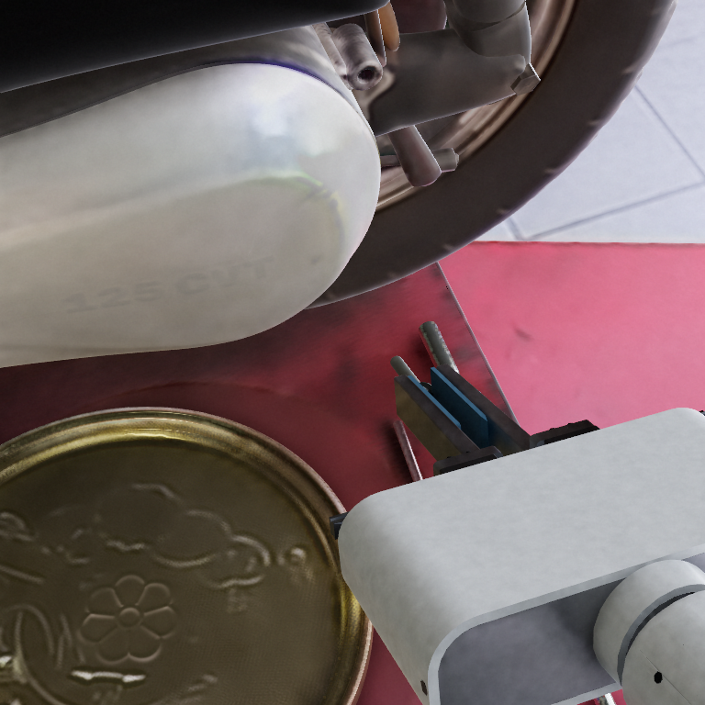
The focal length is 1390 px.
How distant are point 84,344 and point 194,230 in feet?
0.246

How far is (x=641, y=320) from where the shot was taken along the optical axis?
3.744ft

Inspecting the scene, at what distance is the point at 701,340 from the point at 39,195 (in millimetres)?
764

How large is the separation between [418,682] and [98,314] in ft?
0.632

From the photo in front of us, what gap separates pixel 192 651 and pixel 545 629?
0.317m

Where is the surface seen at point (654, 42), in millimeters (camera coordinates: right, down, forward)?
(155, -159, 714)

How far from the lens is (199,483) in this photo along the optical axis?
788 mm

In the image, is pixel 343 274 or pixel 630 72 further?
pixel 343 274

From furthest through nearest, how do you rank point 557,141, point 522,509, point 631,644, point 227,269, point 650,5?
point 557,141
point 650,5
point 227,269
point 522,509
point 631,644

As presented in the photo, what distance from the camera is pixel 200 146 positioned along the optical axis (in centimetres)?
50.4

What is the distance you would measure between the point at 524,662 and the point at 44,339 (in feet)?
0.744

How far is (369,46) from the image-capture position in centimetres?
56.4

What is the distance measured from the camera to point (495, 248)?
1150mm

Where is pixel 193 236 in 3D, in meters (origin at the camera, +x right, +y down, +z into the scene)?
(-0.059, -0.043, 0.519)

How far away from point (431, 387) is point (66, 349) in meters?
0.167

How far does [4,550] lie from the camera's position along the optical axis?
2.510 feet

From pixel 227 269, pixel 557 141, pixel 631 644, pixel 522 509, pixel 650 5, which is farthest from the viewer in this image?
pixel 557 141

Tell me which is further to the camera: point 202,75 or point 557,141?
point 557,141

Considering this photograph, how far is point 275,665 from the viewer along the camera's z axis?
2.346ft

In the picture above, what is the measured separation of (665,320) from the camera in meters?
1.151

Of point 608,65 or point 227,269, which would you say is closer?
point 227,269

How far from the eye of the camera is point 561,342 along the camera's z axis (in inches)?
42.89

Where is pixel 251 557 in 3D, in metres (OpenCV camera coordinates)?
(-0.055, 0.111, 0.756)
